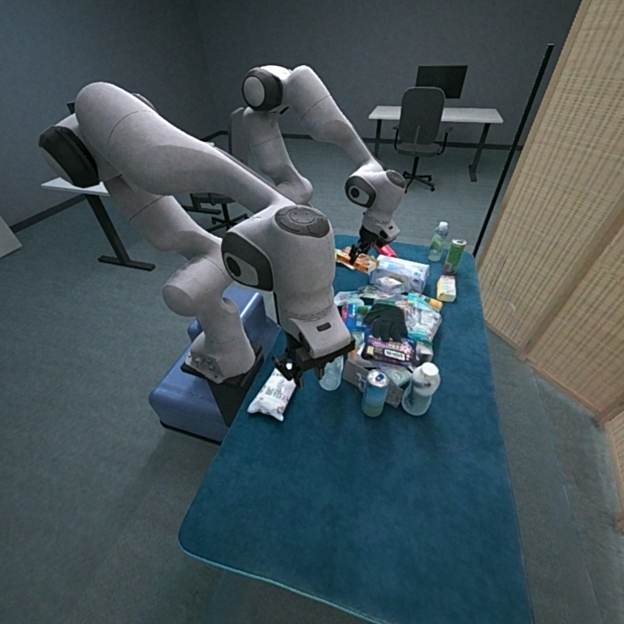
Prompt: i need the depth for the teal plastic package at pixel [426, 322]
Answer in centimetres. Reply in plain English.
Response: Estimated at 102.2 centimeters.

Prompt: Could you tell me how far apart the white bottle at pixel [419, 391] and the point at [578, 311] really are, in centimetres? Reply in plain English.
Response: Looks like 133.6 centimeters.

Prompt: Report the depth value at the black glove at pixel [386, 322]. Answer in centimetres. Reply in plain English.
Response: Close to 96.4 centimeters.

Prompt: Estimate the real-world distance between the black glove at pixel [386, 322] and the teal plastic package at pixel [426, 322]. Answer in centimetres. Reply in plain English.
Response: The distance is about 15.8 centimeters.

Prompt: Compute the depth of the point at [397, 389] in camera coordinates. Answer in centimetres. Reply in plain English.
Response: Looks like 83.3 centimeters.

Prompt: Compute the depth difference, the point at [553, 371] minus the point at [344, 438]. Answer in centimetres. Reply in plain English.
Response: My estimate is 95.2 centimeters.

Prompt: What's the z-distance of the white bottle at pixel [419, 391] from the camera, in centimetres? Reply in plain English.
Response: Looks like 78.0 centimeters.

